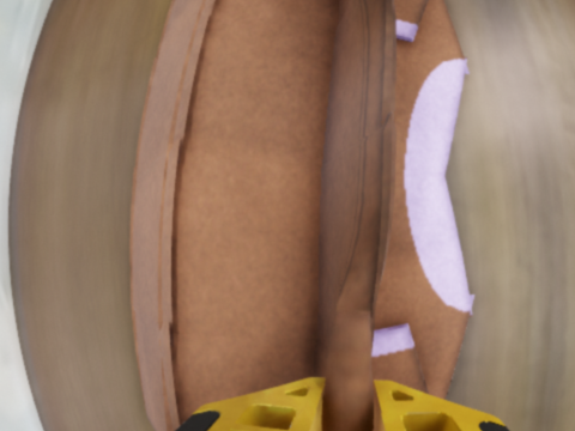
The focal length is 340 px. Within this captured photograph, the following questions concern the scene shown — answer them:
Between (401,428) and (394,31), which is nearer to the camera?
(401,428)

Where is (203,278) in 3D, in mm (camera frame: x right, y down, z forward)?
(-38, 27, 143)

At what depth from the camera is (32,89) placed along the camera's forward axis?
0.233 m

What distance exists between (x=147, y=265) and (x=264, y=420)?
0.381 feet

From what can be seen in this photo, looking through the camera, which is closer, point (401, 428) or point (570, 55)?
point (401, 428)

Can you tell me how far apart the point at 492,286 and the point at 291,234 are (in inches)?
4.96

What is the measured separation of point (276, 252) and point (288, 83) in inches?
3.21

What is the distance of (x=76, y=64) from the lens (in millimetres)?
226

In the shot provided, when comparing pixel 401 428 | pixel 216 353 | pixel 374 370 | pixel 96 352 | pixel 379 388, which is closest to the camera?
pixel 401 428

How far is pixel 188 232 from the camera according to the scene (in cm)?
14.4

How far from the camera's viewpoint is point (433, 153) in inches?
6.99

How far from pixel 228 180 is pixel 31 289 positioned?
206 mm

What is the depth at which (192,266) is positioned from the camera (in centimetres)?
14.3

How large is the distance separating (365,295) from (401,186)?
10.9 cm

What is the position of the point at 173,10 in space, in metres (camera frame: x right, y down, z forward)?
(-0.089, -0.149, 0.206)

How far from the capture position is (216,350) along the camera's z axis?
5.56 inches

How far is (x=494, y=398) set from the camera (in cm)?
16.2

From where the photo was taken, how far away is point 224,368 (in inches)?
5.55

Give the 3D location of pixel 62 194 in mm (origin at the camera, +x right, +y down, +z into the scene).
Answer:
(-170, -20, 215)

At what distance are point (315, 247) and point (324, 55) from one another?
9.8 cm

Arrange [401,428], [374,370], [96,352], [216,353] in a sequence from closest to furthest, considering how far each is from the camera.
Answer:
1. [401,428]
2. [216,353]
3. [374,370]
4. [96,352]

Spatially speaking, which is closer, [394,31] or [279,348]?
[394,31]

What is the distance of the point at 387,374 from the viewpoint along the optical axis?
166mm
